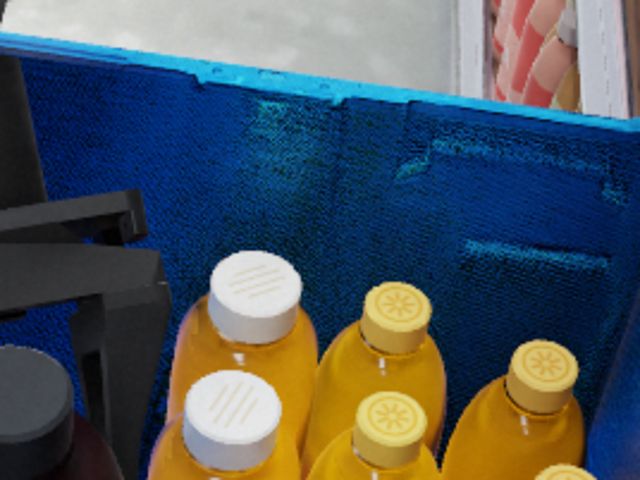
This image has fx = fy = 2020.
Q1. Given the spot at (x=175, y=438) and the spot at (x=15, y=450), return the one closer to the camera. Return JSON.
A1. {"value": "spot at (x=15, y=450)"}

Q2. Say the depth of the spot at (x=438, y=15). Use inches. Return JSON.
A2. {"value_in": 83.4}

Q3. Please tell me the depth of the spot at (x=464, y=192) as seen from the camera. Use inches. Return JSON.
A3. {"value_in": 35.5}

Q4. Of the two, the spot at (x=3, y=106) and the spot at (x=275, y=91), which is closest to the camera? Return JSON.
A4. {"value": "spot at (x=3, y=106)"}

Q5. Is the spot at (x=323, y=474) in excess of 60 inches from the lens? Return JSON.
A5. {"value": false}

